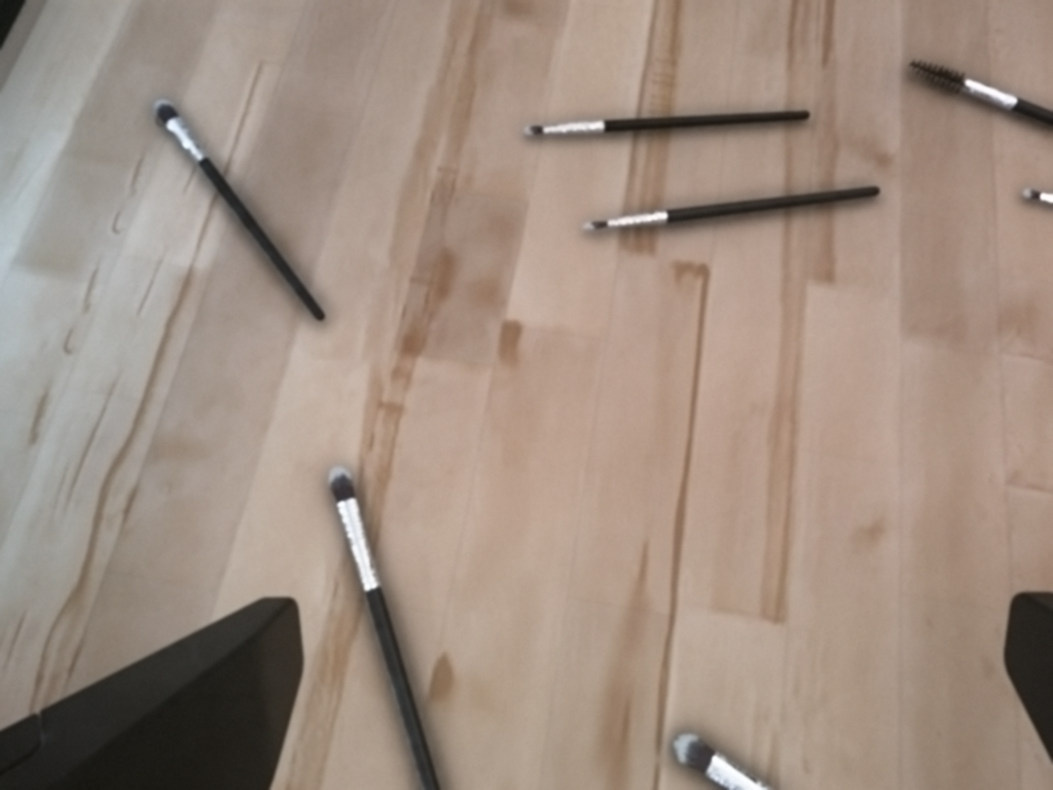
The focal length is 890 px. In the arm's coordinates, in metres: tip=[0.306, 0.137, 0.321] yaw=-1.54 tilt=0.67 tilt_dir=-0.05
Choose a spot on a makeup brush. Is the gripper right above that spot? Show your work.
Makeup brush: pixel (1033, 112)
Going straight down, the gripper lands at: (552, 723)
Offset right in the image ≈ 0.242 m
Offset up in the image ≈ 0.284 m
Image right, in the arm's axes = (cos(yaw), sin(yaw)) = (cos(-1.54), sin(-1.54)) = (0.031, -1.000)
Image up, in the arm's axes = (-sin(yaw), cos(yaw)) = (1.000, 0.031)
Move = offset right · image right + offset up · image up = 0.242 · (0.031, -1.000) + 0.284 · (1.000, 0.031) = (0.292, -0.233) m
Goal = tip + move = (0.306, 0.137) + (0.292, -0.233) = (0.598, -0.096) m
Distance to move = √(0.292² + (-0.233)²) = 0.374 m
Lined up (within 0.02 m)? 0.374 ≥ 0.02, so no
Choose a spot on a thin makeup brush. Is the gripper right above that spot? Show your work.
Thin makeup brush: pixel (713, 121)
Going straight down, the gripper lands at: (552, 723)
Offset right in the image ≈ 0.082 m
Offset up in the image ≈ 0.277 m
Image right, in the arm's axes = (cos(yaw), sin(yaw)) = (cos(-1.54), sin(-1.54)) = (0.031, -1.000)
Image up, in the arm's axes = (-sin(yaw), cos(yaw)) = (1.000, 0.031)
Move = offset right · image right + offset up · image up = 0.082 · (0.031, -1.000) + 0.277 · (1.000, 0.031) = (0.280, -0.073) m
Goal = tip + move = (0.306, 0.137) + (0.280, -0.073) = (0.586, 0.064) m
Distance to move = √(0.280² + (-0.073)²) = 0.289 m
Lined up (within 0.02 m)? 0.289 ≥ 0.02, so no
